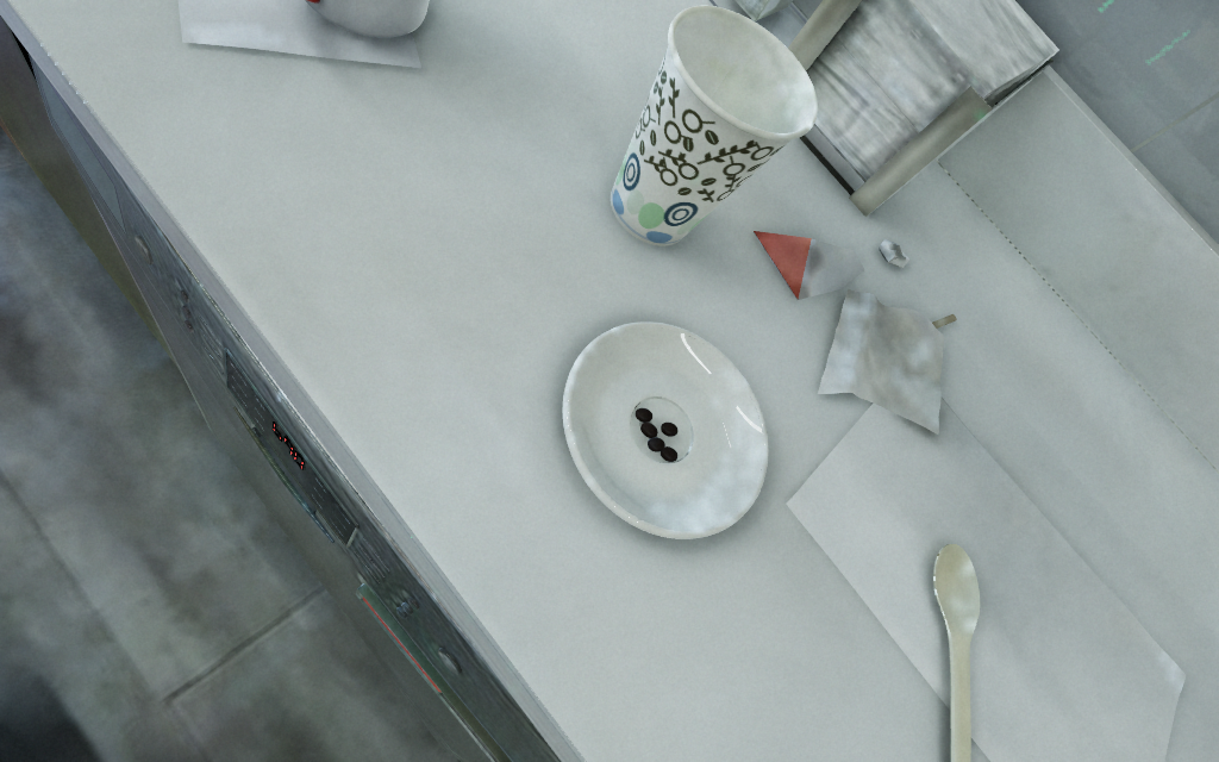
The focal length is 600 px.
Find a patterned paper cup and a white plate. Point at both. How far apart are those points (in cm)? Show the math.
Patterned paper cup: pixel (724, 86), depth: about 35.4 cm
White plate: pixel (675, 378), depth: about 34.5 cm
Offset across the image: about 17.5 cm
Depth offset = 35.4 - 34.5 = 0.9 cm
Straight-line distance = sqrt(offset across the image^2 + depth offset^2) = sqrt(17.5^2 + 0.9^2) = 17.5 cm
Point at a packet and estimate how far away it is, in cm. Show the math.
Pixel: (807, 280)
Opposite edges: (802, 298), (810, 238)
Span in the image = sqrt((810 - 802)^2 + (298 - 238)^2) = 61 px
True span: about 4.5 cm
Distance = focal length * true span / span in the image = 600 * 4.5 / 61 = 44.3 cm
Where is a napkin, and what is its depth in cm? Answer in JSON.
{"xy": [213, 25], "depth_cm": 32.4}
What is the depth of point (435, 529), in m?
0.265
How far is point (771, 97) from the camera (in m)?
0.343
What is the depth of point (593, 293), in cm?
35.3
